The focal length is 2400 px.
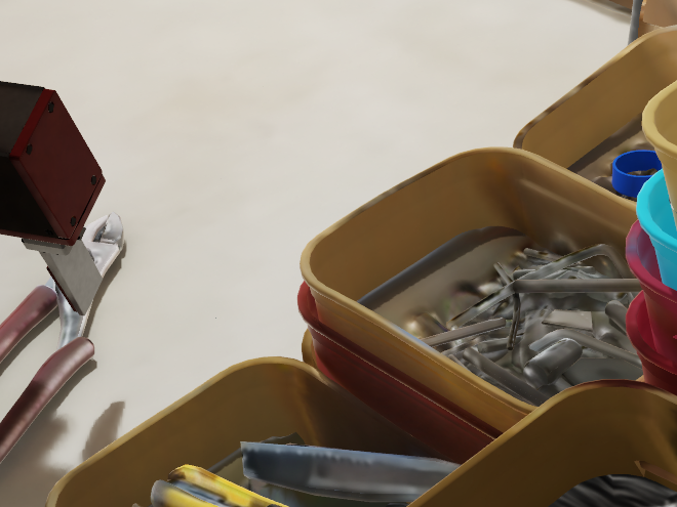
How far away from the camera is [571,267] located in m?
1.238

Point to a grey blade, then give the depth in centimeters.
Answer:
(371, 477), 114.6 centimeters

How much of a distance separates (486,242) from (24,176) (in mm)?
260

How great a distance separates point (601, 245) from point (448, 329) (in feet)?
0.293

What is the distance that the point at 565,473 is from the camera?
1.047m

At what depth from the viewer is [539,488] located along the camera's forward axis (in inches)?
40.81

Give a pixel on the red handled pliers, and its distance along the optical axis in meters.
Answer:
[47,385], 1.296 meters

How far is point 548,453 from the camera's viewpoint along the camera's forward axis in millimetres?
1035

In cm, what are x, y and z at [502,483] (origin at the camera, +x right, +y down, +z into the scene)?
(7.0, 9.8, 101.9)

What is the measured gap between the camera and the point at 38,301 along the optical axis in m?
1.360

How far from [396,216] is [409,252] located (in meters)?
0.024

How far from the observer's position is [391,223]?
123.5 centimetres

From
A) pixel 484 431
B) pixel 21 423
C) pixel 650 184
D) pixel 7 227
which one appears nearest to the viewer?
pixel 650 184

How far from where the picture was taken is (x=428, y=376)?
113.8 centimetres

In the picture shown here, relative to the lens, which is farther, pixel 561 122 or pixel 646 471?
pixel 561 122

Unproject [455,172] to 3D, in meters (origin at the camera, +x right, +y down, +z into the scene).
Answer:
(0.062, -0.042, 1.258)

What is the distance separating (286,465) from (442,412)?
8.9cm

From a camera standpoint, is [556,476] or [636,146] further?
[636,146]

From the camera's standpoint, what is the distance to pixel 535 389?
3.826ft
